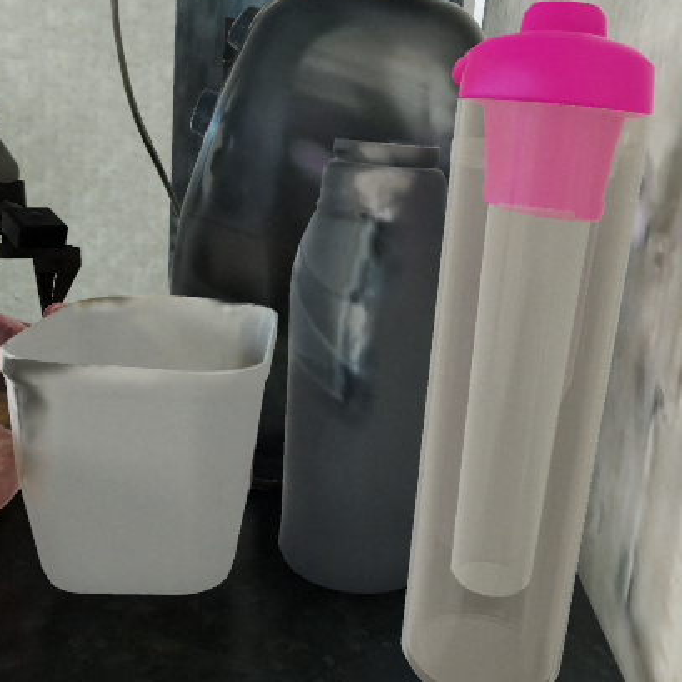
From the camera, how far is the white plastic tub at (95, 474)? Tell me briefly.
The depth is 0.413 meters.

What is the depth value of the bottle at (529, 190)? Tell me briefly.
Approximately 0.319 meters.

Looking at this photo, what's the depth of the spot at (209, 285)? Tell me briefly.
About 0.588 meters from the camera.

Does the spot at (79, 351) appear deeper in the image than the spot at (62, 542)? Reply YES or NO.
YES

Which is closest to the camera between the spot at (299, 184) and the spot at (189, 150)? Tell me briefly.
I'd say the spot at (299, 184).

